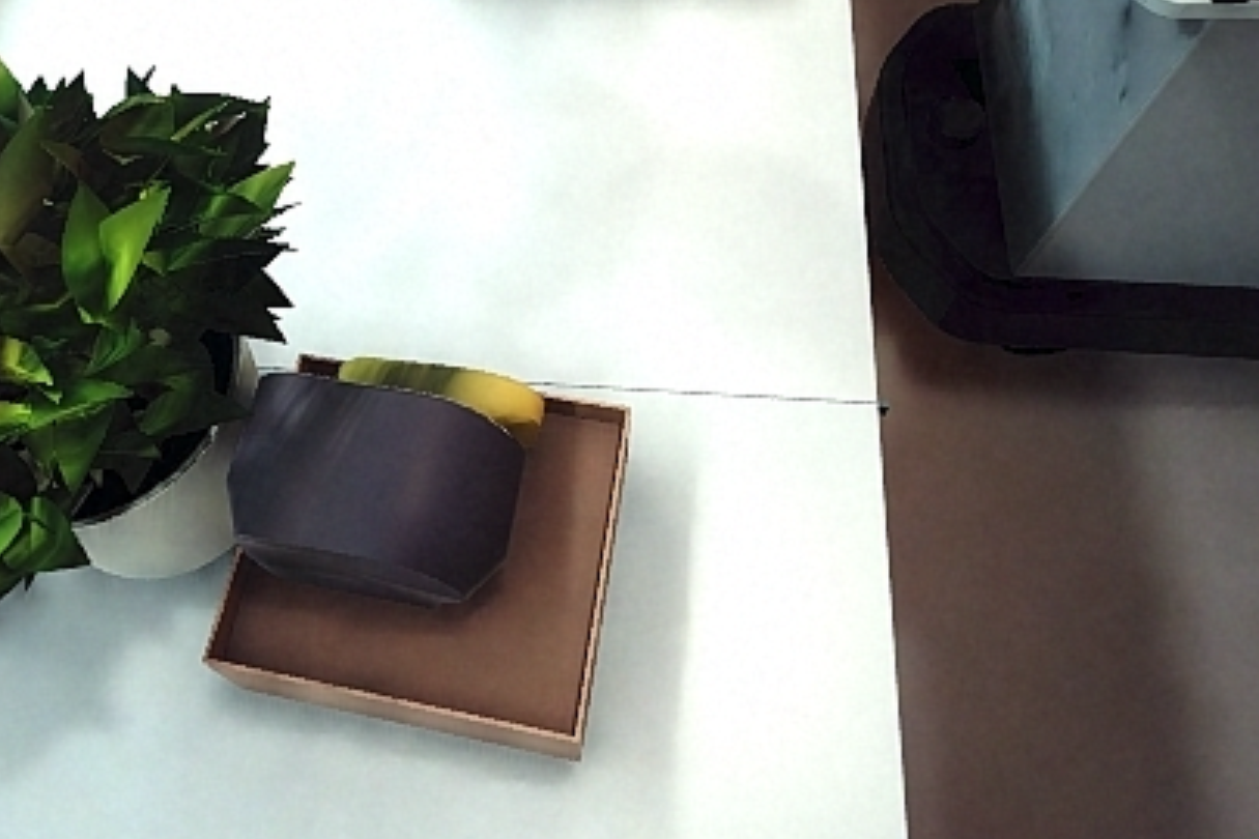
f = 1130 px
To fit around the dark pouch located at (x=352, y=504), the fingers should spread 122 millimetres.
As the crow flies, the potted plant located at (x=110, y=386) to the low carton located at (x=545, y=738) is 231 millimetres.
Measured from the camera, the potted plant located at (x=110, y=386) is 409 millimetres away.
